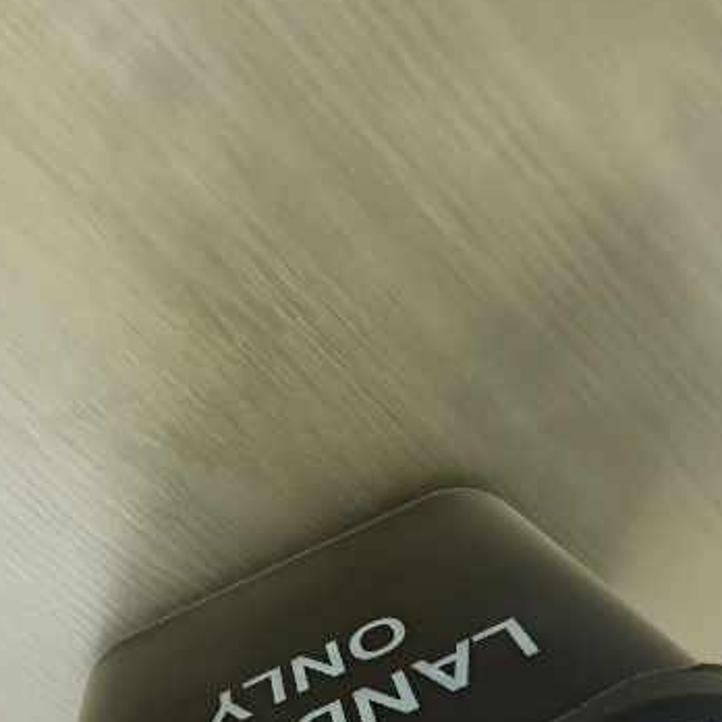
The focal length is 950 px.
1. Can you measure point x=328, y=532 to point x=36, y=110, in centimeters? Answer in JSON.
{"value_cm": 18}
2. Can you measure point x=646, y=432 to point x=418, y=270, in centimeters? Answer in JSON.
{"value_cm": 11}
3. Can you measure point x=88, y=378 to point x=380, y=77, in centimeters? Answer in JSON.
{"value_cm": 14}
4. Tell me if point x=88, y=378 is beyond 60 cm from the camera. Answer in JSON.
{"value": false}
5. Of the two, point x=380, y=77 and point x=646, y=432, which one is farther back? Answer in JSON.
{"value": "point x=646, y=432"}
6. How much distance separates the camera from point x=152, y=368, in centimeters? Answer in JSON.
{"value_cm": 32}
